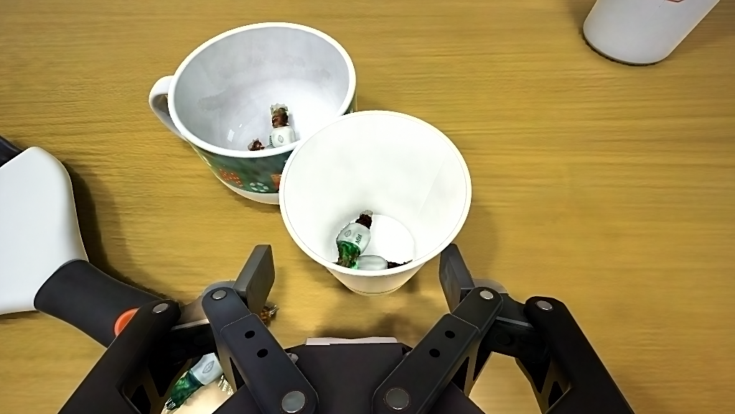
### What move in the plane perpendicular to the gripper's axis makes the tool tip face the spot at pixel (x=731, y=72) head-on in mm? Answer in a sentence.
The in-plane displacement between the gripper axis and the spot at pixel (x=731, y=72) amounts to 378 mm right and 84 mm up.

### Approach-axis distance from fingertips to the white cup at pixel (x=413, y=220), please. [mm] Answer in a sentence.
The approach-axis offset between the TCP and the white cup is 55 mm.

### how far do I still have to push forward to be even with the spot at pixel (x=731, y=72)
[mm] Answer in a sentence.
The remaining forward travel before the fingers are even with the spot at pixel (x=731, y=72) is 205 mm.

